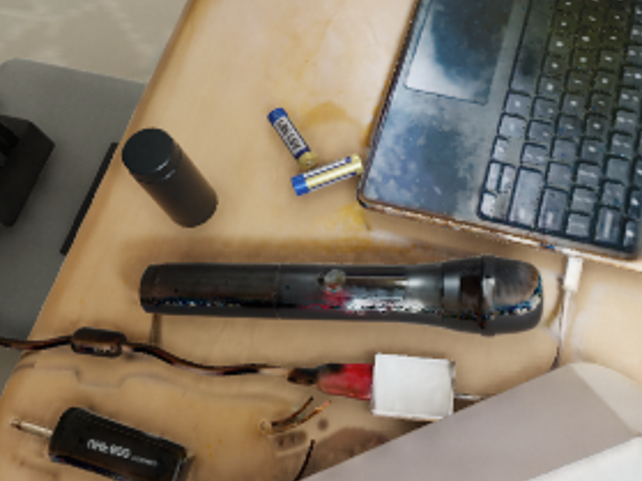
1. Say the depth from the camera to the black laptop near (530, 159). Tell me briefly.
That's 18.9 inches.
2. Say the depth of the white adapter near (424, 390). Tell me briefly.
That's 17.4 inches.
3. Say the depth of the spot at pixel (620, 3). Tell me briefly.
That's 20.0 inches.
